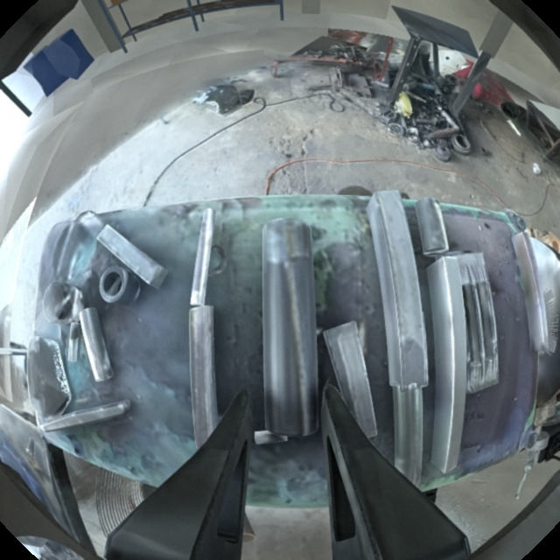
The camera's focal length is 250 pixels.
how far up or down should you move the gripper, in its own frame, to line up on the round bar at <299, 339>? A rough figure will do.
up by 2 cm
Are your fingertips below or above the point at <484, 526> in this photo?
above
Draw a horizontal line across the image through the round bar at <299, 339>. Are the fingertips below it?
yes
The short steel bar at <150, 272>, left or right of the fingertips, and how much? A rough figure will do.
left by 7 cm
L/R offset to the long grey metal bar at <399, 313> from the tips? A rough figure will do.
right by 5 cm
